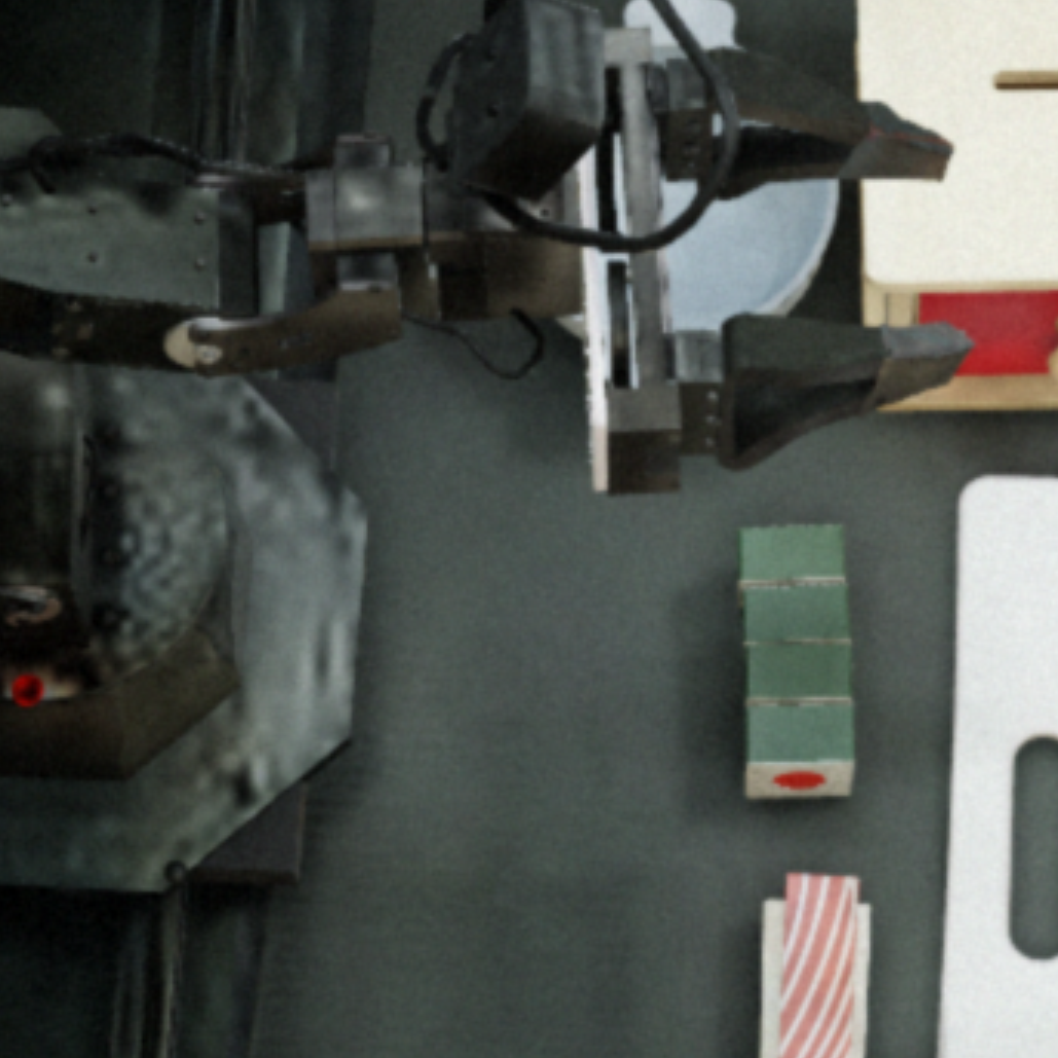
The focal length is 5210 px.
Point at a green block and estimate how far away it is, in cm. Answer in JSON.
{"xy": [775, 667], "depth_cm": 179.3}
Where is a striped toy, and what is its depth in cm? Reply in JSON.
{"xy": [815, 914], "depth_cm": 176.2}
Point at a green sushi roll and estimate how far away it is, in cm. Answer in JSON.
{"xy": [778, 609], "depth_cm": 180.2}
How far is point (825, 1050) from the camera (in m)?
1.744
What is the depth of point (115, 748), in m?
1.769
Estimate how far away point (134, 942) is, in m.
1.786
